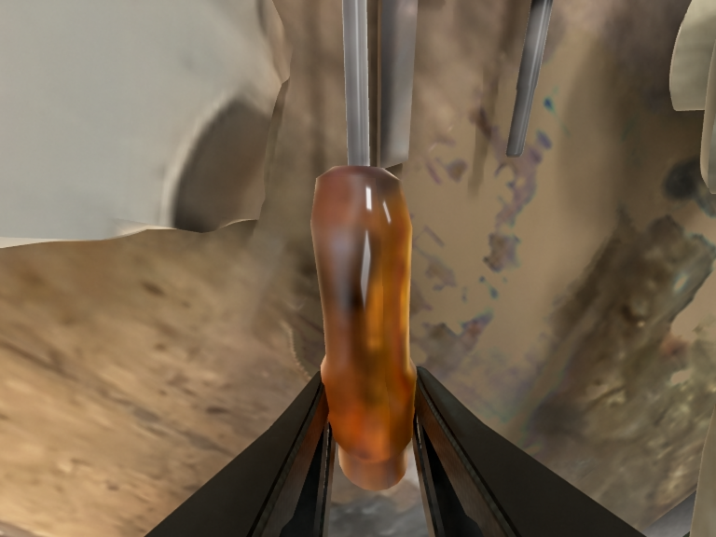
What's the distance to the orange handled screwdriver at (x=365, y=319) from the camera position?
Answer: 6.9 centimeters
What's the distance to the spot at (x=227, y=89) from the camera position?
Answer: 6.5 centimeters
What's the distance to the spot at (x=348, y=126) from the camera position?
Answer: 6.9 centimeters
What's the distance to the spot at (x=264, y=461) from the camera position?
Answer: 4.9 centimeters
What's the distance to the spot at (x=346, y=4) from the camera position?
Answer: 6.2 centimeters
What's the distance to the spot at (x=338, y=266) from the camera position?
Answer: 6.7 centimeters
